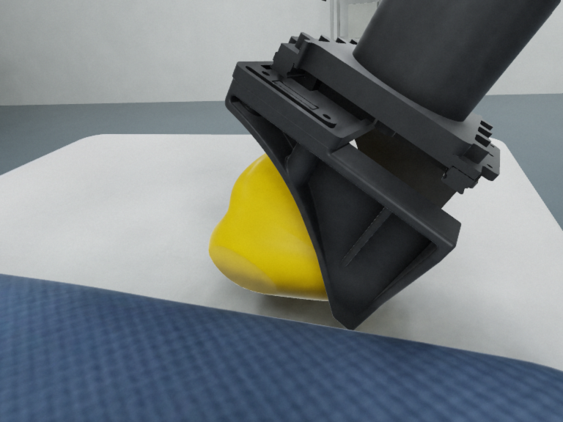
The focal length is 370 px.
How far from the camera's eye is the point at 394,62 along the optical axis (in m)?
0.136

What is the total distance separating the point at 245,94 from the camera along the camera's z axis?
0.136 m

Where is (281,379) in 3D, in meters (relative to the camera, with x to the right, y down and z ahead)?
(0.000, 0.055, 0.119)

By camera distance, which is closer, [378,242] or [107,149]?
[378,242]

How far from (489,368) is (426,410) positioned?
3.0cm

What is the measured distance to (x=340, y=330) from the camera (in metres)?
0.143

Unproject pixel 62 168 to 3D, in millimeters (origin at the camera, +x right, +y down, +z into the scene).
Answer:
(-280, -54, 467)

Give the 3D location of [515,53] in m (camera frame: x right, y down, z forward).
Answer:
(0.086, -0.058, 0.134)

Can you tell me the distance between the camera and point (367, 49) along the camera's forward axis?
144 mm

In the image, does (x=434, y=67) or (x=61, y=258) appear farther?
(x=61, y=258)

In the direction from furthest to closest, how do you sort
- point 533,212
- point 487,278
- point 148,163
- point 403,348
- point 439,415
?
point 148,163, point 533,212, point 487,278, point 403,348, point 439,415

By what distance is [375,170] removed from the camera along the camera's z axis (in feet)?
0.444

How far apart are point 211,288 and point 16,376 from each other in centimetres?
12.0

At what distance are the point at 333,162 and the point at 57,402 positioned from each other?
12.1cm

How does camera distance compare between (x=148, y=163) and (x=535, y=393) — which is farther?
(x=148, y=163)

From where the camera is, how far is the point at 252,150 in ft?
1.523

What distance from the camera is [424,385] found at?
11.4 cm

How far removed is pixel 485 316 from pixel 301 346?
0.123 m

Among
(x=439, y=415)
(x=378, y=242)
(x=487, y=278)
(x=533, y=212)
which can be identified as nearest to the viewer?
(x=439, y=415)

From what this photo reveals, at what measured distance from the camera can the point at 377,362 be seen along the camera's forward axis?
123 millimetres

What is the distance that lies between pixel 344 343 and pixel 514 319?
0.390 ft

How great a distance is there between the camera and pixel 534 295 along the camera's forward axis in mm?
208

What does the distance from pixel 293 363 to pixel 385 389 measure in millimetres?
31
